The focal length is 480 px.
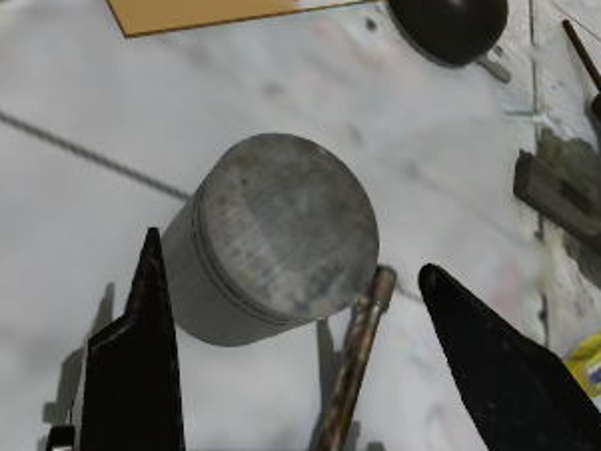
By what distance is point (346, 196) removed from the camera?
0.139 metres

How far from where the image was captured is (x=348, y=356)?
178 mm

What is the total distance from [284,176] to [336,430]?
0.292 feet

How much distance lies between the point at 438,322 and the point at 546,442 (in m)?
0.036

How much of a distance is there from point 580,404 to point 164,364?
0.269 ft

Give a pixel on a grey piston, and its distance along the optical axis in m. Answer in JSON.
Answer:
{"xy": [272, 236], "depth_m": 0.122}

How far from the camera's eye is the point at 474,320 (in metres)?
0.115

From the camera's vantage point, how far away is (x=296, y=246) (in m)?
0.124

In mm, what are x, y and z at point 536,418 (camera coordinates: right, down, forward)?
(46, 38, 98)

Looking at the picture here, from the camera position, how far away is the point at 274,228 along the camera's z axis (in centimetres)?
12.2

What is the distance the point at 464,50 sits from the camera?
27.4cm

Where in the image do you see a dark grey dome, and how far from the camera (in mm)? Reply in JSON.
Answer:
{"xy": [432, 4], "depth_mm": 259}

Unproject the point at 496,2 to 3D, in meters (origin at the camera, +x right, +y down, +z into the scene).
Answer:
(0.110, -0.126, 0.268)

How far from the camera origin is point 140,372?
6.4 cm

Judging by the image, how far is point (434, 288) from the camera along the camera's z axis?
0.127m

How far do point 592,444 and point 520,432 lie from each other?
0.013m
